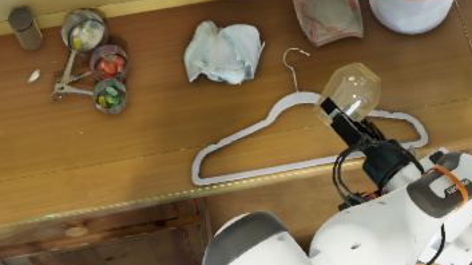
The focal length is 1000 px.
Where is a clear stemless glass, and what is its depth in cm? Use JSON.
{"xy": [360, 87], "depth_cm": 162.8}
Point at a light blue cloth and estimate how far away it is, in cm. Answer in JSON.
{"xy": [221, 60], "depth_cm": 189.5}
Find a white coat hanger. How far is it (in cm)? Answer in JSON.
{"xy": [300, 97], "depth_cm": 187.7}
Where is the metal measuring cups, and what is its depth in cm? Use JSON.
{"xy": [88, 18], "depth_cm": 195.0}
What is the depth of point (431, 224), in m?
1.28
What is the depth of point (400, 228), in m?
1.22
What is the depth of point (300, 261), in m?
1.14
